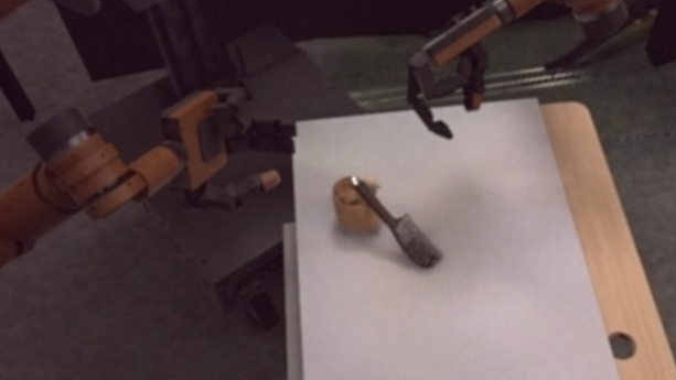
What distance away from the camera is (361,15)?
2.518 m

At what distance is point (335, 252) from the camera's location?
140.6cm

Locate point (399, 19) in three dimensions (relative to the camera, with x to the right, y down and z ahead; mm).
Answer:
(196, -539, 2532)

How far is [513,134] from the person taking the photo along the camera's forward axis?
1.535 meters

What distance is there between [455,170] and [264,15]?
1.186 metres

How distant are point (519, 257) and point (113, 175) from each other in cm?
68.8

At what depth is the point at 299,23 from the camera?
2.527 metres

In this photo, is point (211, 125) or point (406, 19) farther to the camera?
point (406, 19)

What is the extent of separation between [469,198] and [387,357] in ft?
1.147

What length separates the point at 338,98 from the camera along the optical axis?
6.400 feet

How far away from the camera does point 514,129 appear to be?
1.543m

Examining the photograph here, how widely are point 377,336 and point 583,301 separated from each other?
0.352 meters

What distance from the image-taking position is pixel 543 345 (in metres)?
1.260

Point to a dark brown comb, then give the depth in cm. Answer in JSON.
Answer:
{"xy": [392, 226], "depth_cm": 136.1}

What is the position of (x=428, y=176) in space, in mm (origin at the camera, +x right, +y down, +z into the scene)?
(170, -25, 1491)

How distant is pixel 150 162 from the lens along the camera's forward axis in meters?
1.162

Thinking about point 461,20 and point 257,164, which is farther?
point 257,164

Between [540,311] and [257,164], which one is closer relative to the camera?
[540,311]
